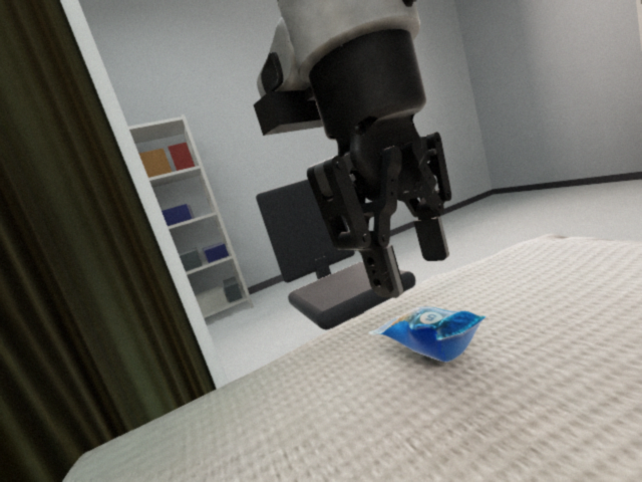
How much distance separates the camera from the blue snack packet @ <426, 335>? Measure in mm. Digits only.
235

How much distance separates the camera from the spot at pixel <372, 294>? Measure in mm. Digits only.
1139

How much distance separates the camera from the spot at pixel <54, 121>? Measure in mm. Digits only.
491

